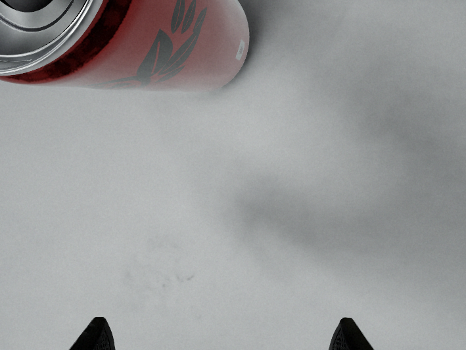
Does the TCP fall short of the spot at pixel (227, 15) after 4 centimeters along its heading? (Y/N)
Y.
What's the planar correction from the current tool axis to the spot at pixel (227, 15)? Measure in cm. Use a full sentence.
Before approaching the spot at pixel (227, 15), the arm must first move 0.2 centimeters right and 10.2 centimeters up.
How much left-right adjustment before the fingers are lined up with the spot at pixel (122, 104)? Measure in cm. Use a full sentence.
The left/right gap between the gripper fingers and the spot at pixel (122, 104) measures 6.6 centimeters left.
